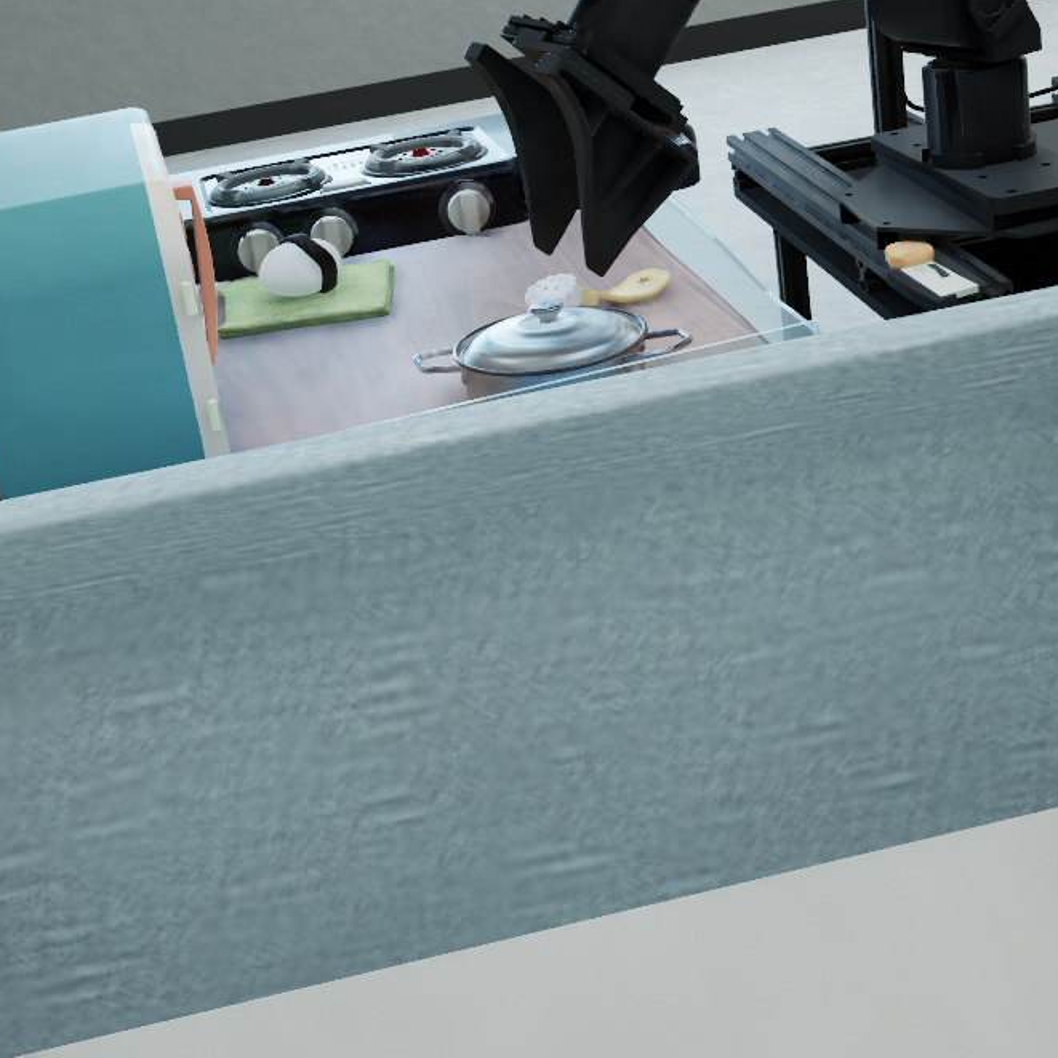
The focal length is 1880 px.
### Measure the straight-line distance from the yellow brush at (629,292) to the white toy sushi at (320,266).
Roughly 0.195 m in a straight line.

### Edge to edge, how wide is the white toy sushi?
Best guess: 0.049 m.

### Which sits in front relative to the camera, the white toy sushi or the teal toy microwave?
the teal toy microwave

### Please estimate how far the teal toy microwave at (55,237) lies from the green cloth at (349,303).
Approximately 0.305 m.

